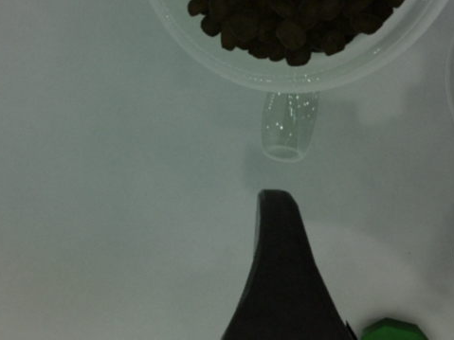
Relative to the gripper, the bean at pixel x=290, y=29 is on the left.
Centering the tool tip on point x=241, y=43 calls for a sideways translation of 1 in to the left.
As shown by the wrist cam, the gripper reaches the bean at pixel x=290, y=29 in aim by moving up.
